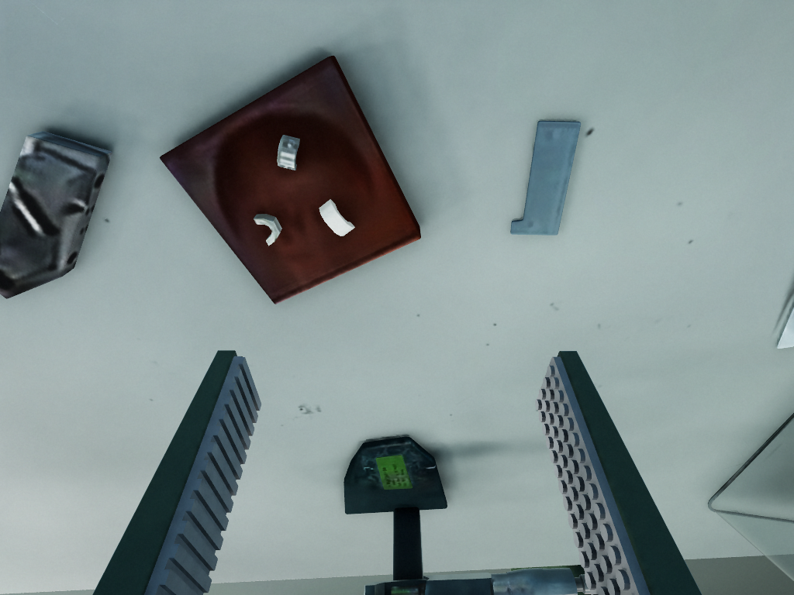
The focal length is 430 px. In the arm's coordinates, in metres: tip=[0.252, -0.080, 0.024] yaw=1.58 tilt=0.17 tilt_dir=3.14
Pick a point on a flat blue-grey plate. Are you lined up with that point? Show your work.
Flat blue-grey plate: pixel (540, 184)
Going straight down, the gripper lands at: (396, 211)
Offset right in the image ~ 0.082 m
Offset up in the image ~ 0.010 m
Image right, in the arm's axes = (cos(yaw), sin(yaw)) = (cos(1.58), sin(1.58)) = (-0.009, 1.000)
Image up, in the arm's axes = (-sin(yaw), cos(yaw)) = (-1.000, -0.009)
Move = offset right * image right + offset up * image up = 0.082 * (-0.009, 1.000) + 0.010 * (-1.000, -0.009) = (-0.011, 0.082) m
Goal = tip + move = (0.252, -0.080) + (-0.011, 0.082) = (0.241, 0.002) m
Length of the move = sqrt((-0.011)**2 + 0.082**2) = 0.083 m
Lined up (within 0.02 m)? 0.083 >= 0.02, so no
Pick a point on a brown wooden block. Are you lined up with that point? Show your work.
Brown wooden block: pixel (353, 163)
Going straight down, the gripper lands at: (396, 211)
Offset right in the image ~ -0.023 m
Offset up in the image ~ 0.026 m
Image right, in the arm's axes = (cos(yaw), sin(yaw)) = (cos(1.58), sin(1.58)) = (-0.009, 1.000)
Image up, in the arm's axes = (-sin(yaw), cos(yaw)) = (-1.000, -0.009)
Move = offset right * image right + offset up * image up = -0.023 * (-0.009, 1.000) + 0.026 * (-1.000, -0.009) = (-0.026, -0.023) m
Goal = tip + move = (0.252, -0.080) + (-0.026, -0.023) = (0.226, -0.103) m
Length of the move = sqrt((-0.026)**2 + (-0.023)**2) = 0.035 m
Lined up (within 0.02 m)? 0.035 >= 0.02, so no
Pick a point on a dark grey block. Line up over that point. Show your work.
Dark grey block: pixel (50, 242)
Going straight down, the gripper lands at: (396, 211)
Offset right in the image ~ -0.202 m
Offset up in the image ~ -0.019 m
Image right, in the arm's axes = (cos(yaw), sin(yaw)) = (cos(1.58), sin(1.58)) = (-0.009, 1.000)
Image up, in the arm's axes = (-sin(yaw), cos(yaw)) = (-1.000, -0.009)
Move = offset right * image right + offset up * image up = -0.202 * (-0.009, 1.000) + (-0.019) * (-1.000, -0.009) = (0.021, -0.202) m
Goal = tip + move = (0.252, -0.080) + (0.021, -0.202) = (0.273, -0.282) m
Length of the move = sqrt(0.021**2 + (-0.202)**2) = 0.203 m
Lined up before moving (within 0.02 m)? 0.203 >= 0.02, so no
